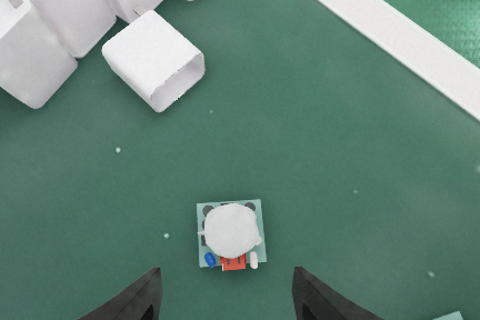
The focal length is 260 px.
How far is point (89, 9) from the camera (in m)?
0.19
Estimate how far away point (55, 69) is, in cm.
18.9
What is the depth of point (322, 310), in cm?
8.0
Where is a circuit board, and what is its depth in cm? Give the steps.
Location: (231, 229)
Endpoints: (228, 201), (233, 269)
Apparent size = √((233 - 228)² + (269 - 201)²) = 68 px
Real size ≈ 4.4 cm
Depth = focal length × real size / apparent size = 260 × 4.4 / 68 = 16.8 cm
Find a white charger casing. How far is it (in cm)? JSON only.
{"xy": [21, 39], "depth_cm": 15.9}
